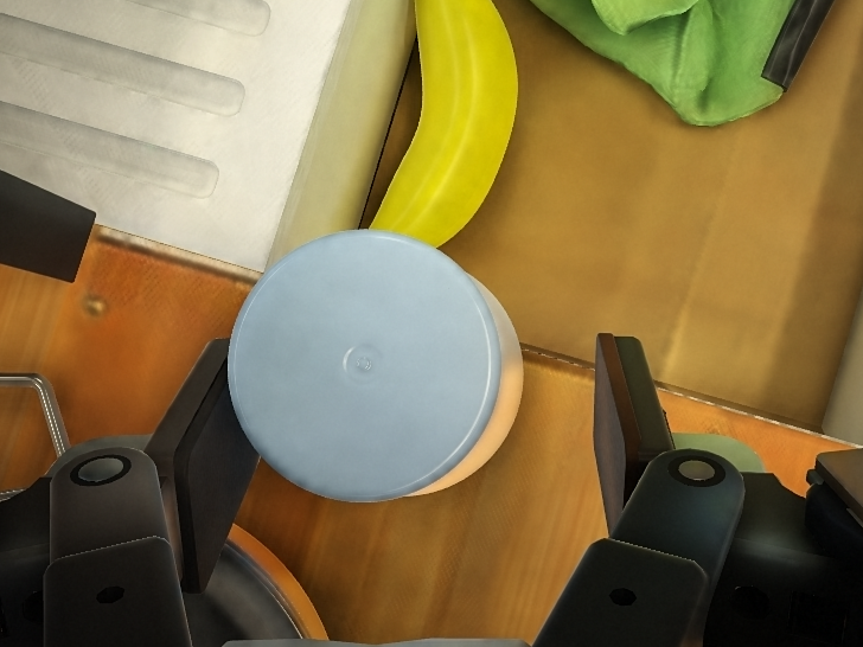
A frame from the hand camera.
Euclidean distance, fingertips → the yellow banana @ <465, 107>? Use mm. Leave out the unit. 132
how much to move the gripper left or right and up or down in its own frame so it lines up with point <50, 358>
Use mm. left 80 / down 11
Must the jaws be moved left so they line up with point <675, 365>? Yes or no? no
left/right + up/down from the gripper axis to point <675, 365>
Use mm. right 64 / down 52
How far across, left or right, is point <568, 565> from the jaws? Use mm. right 26
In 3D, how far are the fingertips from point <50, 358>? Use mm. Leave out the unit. 87
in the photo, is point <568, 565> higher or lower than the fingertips lower
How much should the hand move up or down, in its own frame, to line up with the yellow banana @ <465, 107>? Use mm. up 21
